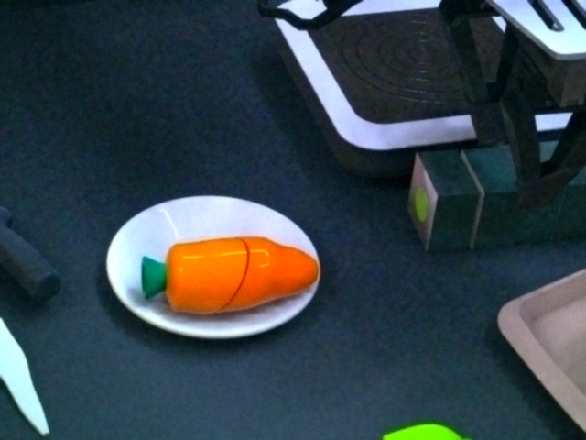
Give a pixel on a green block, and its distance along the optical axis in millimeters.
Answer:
(436, 216), 643 millimeters

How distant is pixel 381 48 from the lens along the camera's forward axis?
2.430 feet

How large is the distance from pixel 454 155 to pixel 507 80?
0.046 meters

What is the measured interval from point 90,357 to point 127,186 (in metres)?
0.124

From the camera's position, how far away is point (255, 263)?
590 millimetres

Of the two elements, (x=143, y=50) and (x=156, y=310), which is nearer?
(x=156, y=310)

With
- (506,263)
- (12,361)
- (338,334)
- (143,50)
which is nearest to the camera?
(12,361)

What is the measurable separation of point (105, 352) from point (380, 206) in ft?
0.573

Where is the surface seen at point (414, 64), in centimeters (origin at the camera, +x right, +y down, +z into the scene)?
(6.7, -8.6, 73.0)

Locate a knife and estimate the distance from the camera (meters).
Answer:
[20,380], 0.564 meters

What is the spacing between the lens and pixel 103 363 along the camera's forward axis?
1.909ft

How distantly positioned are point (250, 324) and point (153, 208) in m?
0.092

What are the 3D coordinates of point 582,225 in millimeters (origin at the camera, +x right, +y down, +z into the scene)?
(148, 3, 671)

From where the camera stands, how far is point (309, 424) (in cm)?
56.4

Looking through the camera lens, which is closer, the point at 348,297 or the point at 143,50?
the point at 348,297

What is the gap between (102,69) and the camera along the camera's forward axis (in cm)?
76.3

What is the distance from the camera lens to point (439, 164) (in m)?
0.654

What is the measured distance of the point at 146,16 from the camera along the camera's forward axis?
0.812m

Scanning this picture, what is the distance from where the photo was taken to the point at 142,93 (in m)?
0.747
